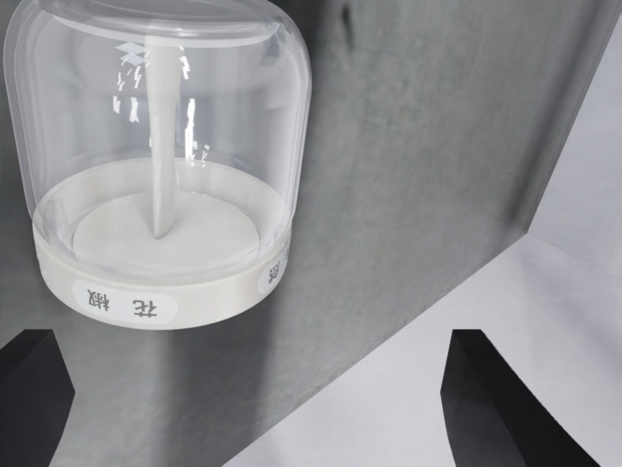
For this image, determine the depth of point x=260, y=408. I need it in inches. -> 14.9
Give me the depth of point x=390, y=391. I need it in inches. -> 18.1
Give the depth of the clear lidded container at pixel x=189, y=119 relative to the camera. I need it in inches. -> 4.6
